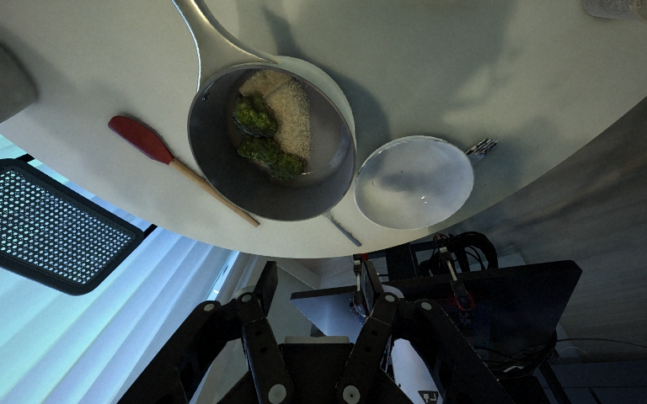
- What distance is the spatula at x=131, y=133 from the robot's fingertips, in millimetres?
- 424 mm.
- Which way and how far, horizontally and vertically, to line the fingers up with the pot at x=253, y=195, in millimetres?
- Left by 108 mm, up by 12 mm.
- Which way is the white bowl at x=423, y=198 from the fingertips, left or right, and how far, in millimetres?
- Right by 188 mm.
- teleop check: sideways distance from claw to the broccoli floret at x=279, y=169, in millimetres?
- Left by 68 mm.
- Do we move right or left to line up with the point at x=141, y=98?
- Left.
